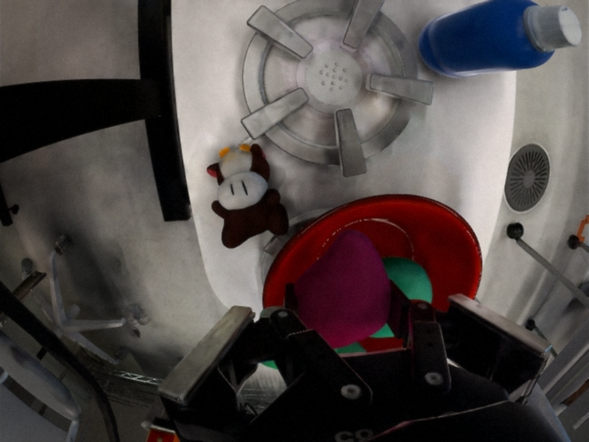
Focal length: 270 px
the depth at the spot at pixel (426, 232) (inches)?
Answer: 7.5in
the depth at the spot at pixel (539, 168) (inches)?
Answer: 24.1in
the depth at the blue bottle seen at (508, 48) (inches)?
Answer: 3.5in
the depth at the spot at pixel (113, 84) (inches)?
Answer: 13.1in
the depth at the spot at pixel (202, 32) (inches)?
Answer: 6.6in
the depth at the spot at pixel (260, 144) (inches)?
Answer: 8.1in
